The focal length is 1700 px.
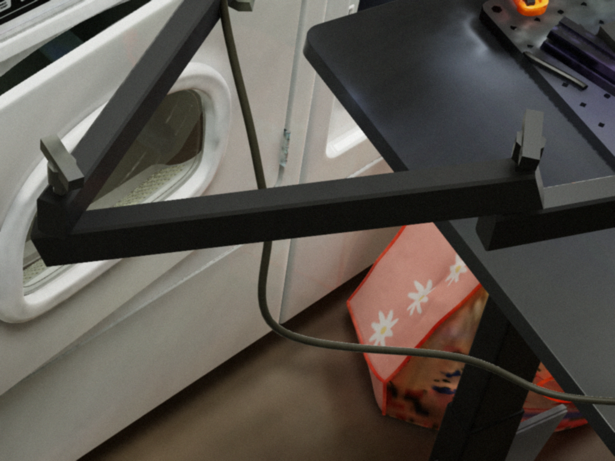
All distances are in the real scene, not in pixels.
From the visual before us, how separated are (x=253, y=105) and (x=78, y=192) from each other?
45.84 inches

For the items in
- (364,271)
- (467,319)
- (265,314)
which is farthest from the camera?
(364,271)

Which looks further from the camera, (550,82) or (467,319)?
(467,319)

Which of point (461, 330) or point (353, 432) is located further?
point (353, 432)

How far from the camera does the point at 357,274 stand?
2555 mm

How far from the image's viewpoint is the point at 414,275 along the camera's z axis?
95.98 inches

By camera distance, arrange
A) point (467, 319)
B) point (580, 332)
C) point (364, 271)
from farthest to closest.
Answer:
point (364, 271) → point (467, 319) → point (580, 332)

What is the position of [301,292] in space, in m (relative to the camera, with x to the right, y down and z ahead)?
(-0.008, 0.089, 2.459)

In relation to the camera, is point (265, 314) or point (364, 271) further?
point (364, 271)

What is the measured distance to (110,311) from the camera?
203.9 centimetres

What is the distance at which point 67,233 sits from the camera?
0.866 metres

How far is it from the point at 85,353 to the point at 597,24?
897mm

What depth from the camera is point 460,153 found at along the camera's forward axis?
4.512ft

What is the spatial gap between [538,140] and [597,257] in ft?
1.766

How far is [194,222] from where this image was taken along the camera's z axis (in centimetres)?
85.6

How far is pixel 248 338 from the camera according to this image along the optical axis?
95.62 inches

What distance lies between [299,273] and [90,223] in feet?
5.078

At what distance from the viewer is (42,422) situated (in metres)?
2.154

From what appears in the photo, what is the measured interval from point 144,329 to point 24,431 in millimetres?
199

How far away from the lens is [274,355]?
2.554m

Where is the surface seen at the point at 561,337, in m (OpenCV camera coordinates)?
(0.188, 0.079, 1.263)

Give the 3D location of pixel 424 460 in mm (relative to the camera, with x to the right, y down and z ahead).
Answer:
(169, 332, 2462)

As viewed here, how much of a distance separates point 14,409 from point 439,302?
61.5cm
